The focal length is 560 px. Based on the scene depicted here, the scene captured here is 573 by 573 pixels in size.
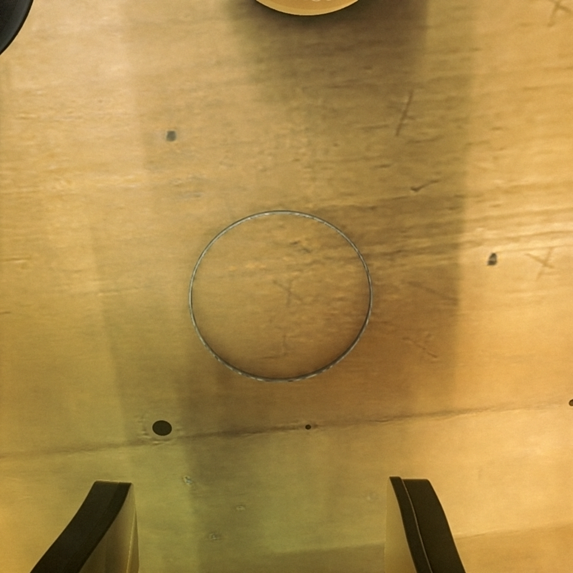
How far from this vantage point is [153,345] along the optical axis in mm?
249

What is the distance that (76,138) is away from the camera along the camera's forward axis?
21.7 cm

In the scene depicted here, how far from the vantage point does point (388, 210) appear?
0.764 feet

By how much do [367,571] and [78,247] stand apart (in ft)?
0.734

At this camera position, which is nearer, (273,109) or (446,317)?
(273,109)

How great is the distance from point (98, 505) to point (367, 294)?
0.171m

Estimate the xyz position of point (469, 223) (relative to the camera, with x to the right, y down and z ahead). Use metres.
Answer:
(0.077, -0.027, 0.236)

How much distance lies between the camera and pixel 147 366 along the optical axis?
0.252m

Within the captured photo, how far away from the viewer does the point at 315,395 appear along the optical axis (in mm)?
262

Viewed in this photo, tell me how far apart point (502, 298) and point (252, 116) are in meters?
0.134

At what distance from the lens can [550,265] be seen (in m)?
0.245

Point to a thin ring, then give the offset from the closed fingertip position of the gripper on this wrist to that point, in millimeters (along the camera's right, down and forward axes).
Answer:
[219, 235], offset (-23, -64, 125)

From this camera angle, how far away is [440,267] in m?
0.243

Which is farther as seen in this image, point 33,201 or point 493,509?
point 493,509

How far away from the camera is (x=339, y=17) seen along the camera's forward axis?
207 mm

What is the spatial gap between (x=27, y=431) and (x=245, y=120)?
0.173 meters

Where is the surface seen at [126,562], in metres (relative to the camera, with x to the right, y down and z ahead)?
(-0.027, 0.046, 0.094)

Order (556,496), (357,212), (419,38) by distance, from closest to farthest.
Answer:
(419,38)
(357,212)
(556,496)
